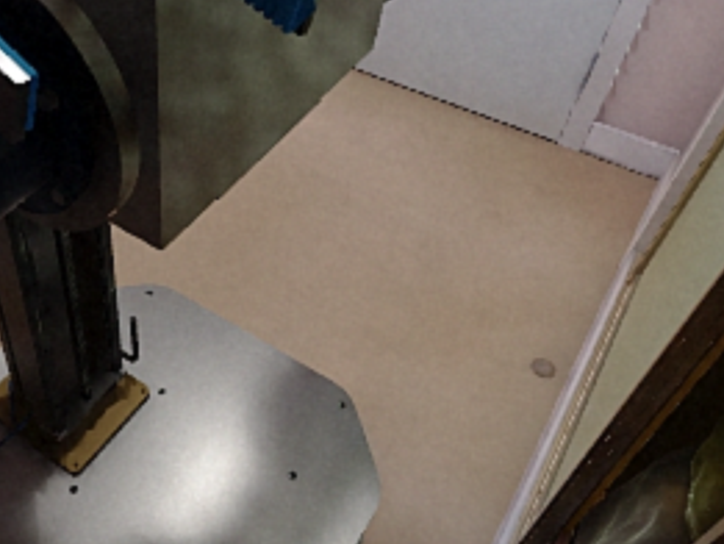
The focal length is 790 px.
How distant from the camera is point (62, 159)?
1.246ft

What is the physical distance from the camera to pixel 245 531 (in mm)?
1035

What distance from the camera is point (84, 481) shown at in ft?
3.372

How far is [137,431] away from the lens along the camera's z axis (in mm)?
1094

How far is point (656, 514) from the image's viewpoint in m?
1.220

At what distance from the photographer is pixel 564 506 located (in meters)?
1.242

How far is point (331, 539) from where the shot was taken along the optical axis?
1.055 m
